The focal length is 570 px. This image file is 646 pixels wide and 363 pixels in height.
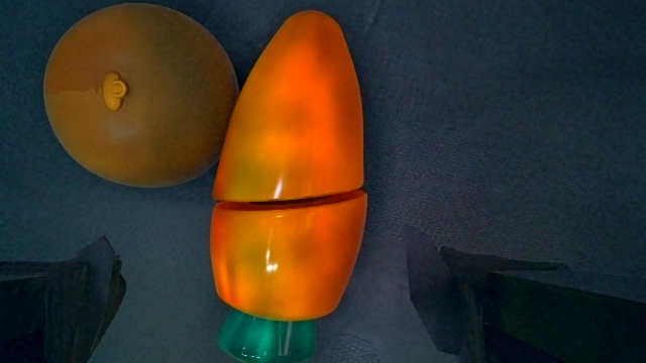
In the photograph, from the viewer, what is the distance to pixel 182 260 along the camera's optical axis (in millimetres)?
159

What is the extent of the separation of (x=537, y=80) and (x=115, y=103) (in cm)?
10.8

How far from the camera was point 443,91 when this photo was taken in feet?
0.507

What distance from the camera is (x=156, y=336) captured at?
0.528ft

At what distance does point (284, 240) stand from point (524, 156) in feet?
0.245

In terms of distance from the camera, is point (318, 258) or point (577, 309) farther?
point (318, 258)

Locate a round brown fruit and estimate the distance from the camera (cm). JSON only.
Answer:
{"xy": [145, 92], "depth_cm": 12.3}

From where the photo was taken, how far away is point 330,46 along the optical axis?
13.3 cm

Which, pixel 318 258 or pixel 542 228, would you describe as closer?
pixel 318 258

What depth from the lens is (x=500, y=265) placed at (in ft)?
0.321

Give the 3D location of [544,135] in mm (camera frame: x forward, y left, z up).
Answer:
(155, -60, 13)

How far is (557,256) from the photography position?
158 millimetres

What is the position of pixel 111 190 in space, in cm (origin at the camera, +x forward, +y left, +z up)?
(15.8, 5.8, -0.2)

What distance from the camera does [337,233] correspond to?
12.6 centimetres

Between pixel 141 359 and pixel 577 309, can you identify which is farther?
pixel 141 359

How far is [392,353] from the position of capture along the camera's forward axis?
161 mm

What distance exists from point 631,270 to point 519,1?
80mm
